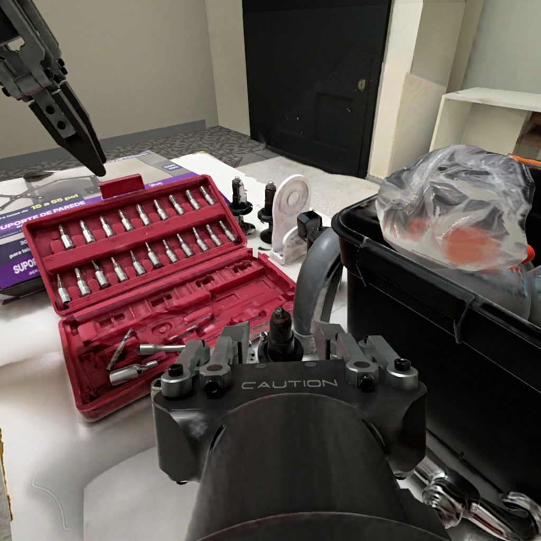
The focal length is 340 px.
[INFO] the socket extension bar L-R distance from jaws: 127 mm to the left
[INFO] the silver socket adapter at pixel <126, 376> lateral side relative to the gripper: left
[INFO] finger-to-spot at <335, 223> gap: 81 mm
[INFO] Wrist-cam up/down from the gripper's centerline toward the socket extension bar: down
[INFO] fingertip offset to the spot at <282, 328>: 2 mm to the right, then 9 mm down, then 21 mm forward
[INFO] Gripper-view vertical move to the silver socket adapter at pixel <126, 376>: down
